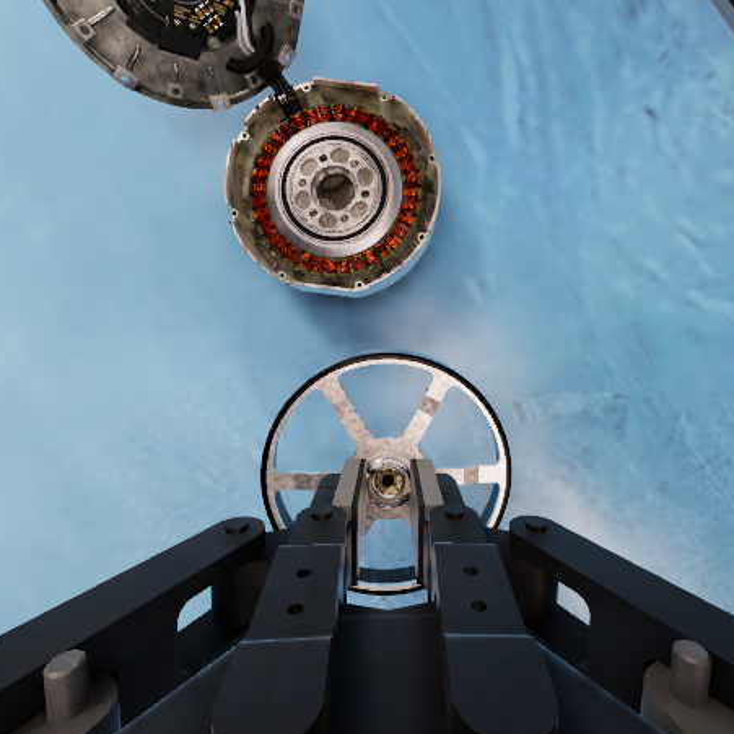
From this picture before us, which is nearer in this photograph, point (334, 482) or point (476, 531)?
point (476, 531)

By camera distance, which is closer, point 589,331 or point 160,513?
point 589,331

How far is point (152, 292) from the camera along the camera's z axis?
249mm

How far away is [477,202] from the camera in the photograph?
22.7 centimetres

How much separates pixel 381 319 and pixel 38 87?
21.9cm

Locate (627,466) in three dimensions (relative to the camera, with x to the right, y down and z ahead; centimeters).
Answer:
(13.5, 5.0, 22.1)

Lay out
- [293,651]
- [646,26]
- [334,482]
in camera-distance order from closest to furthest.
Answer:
[293,651]
[334,482]
[646,26]

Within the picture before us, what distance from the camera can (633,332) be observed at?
0.718 feet

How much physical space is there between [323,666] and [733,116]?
0.969 feet

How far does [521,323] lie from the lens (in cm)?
22.6

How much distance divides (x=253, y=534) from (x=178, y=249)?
18.8 centimetres

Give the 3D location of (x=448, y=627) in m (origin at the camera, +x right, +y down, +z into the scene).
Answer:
(0.013, 0.037, 0.066)

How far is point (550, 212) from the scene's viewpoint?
0.222m

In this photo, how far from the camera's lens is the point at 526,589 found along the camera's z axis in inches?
3.91

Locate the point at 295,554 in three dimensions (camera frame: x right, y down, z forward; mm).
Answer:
(-12, 34, 87)

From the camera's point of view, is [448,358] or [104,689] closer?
[104,689]

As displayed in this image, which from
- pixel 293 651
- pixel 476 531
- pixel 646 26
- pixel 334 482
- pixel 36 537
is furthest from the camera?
pixel 36 537

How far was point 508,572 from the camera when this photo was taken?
0.329 ft

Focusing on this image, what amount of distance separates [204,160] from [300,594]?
0.766 feet

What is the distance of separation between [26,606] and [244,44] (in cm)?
29.6

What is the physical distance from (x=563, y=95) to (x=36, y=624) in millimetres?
276

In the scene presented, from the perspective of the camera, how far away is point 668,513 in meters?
0.220

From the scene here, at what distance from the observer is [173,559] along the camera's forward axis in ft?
0.314
